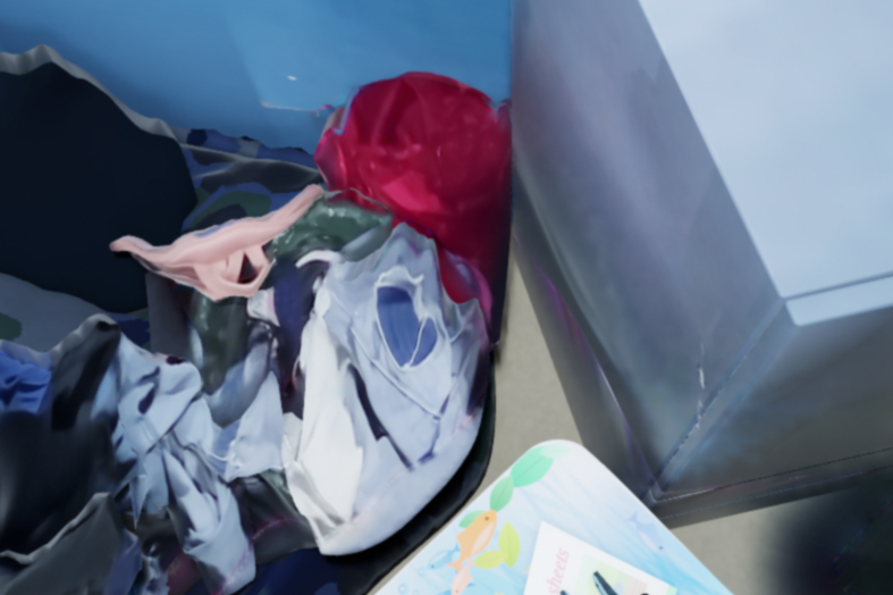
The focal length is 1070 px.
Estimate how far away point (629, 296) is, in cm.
101.3
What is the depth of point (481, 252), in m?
1.44
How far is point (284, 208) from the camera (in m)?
1.45
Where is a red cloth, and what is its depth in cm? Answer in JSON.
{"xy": [431, 124], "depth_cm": 147.6}
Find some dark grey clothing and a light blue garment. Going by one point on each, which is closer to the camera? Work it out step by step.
Dark grey clothing: at (43, 589), depth ≈ 110.3 cm
Light blue garment: at (204, 483), depth ≈ 136.0 cm
Depths: 110.3 < 136.0
Closer: dark grey clothing
